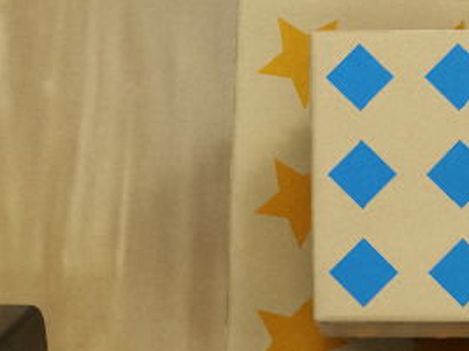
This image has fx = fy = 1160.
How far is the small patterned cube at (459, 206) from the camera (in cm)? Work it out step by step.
Physical size ≈ 3.1 cm
Edges: (459, 30), (459, 336)
Apparent size = 336 − 30 = 306 px
Depth = focal length × physical size / apparent size = 1160 × 3.1 / 306 = 11.8 cm
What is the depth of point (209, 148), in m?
0.199
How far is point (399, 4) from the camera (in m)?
0.146
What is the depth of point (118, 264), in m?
0.197
